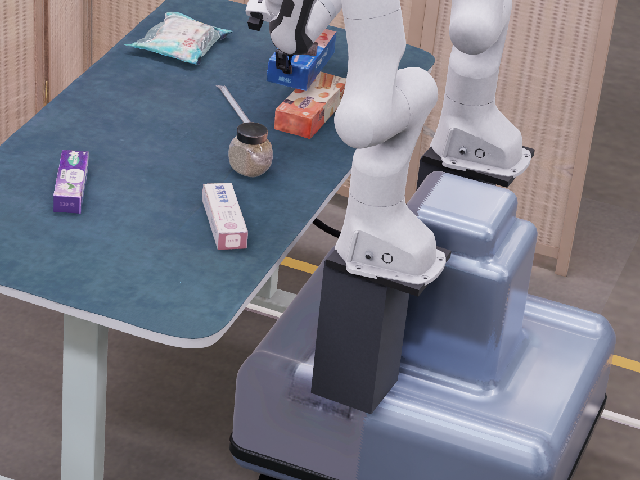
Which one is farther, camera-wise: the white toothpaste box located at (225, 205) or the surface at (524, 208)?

the surface at (524, 208)

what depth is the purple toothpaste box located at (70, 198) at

3.88 meters

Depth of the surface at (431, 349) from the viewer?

4.09 meters

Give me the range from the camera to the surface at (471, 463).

3.96 meters

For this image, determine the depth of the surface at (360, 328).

3.87 meters

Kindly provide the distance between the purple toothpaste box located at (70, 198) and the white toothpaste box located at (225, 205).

0.32 meters

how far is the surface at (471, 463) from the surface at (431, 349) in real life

0.27 meters

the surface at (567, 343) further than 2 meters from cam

yes

